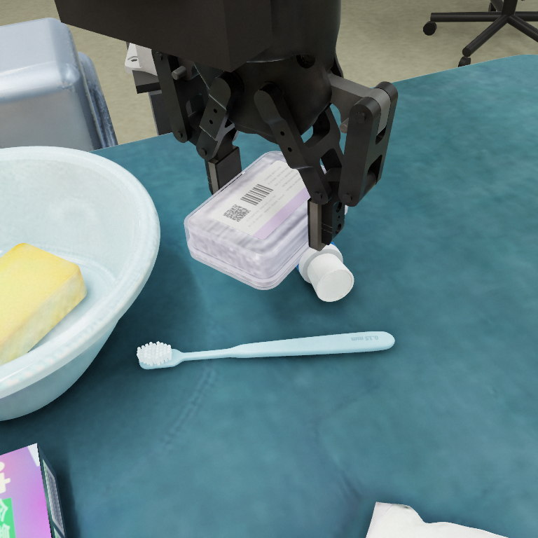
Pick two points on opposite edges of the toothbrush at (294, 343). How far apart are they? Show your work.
Actual size ≈ 18.6 cm
Opposite edges: (137, 356), (392, 336)
Size in pixels = √((392 − 137)² + (356 − 336)²) = 256 px
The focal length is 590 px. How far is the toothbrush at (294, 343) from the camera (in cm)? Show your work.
Depth = focal length × actual size ÷ size in pixels = 590 × 18.6 ÷ 256 = 42.9 cm
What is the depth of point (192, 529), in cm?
34.5
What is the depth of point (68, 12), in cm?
23.6
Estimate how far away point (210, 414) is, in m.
0.40
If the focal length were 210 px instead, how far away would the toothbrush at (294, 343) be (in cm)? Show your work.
Depth = focal length × actual size ÷ size in pixels = 210 × 18.6 ÷ 256 = 15.3 cm
